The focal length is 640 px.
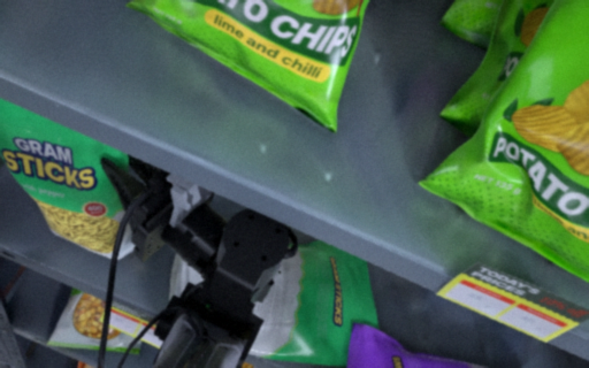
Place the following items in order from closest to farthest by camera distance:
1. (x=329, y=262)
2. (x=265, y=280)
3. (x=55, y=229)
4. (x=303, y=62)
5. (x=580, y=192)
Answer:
(x=580, y=192) → (x=303, y=62) → (x=265, y=280) → (x=55, y=229) → (x=329, y=262)

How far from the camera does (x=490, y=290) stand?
19.89 inches

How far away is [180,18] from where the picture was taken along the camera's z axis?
538 millimetres

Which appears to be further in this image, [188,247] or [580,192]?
[188,247]

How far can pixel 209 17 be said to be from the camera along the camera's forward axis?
0.530 meters

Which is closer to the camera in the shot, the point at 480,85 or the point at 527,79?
the point at 527,79

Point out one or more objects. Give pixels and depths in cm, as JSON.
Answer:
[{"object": "price card", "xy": [548, 311], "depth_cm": 50.2}]

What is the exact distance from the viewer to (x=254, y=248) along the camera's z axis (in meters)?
0.542

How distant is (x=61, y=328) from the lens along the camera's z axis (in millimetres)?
1121

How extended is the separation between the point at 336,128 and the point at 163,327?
0.776ft

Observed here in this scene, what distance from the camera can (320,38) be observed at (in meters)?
0.516

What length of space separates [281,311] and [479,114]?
0.363 metres

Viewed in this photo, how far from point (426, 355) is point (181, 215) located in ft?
1.412

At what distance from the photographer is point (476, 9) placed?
0.638 meters

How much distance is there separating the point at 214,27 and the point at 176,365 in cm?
27.0

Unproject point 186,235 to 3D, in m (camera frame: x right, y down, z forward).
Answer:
(-0.103, 0.049, 0.614)

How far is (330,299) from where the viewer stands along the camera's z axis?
84.3 cm

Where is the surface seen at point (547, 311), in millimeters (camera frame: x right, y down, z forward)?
(197, 99, 503)
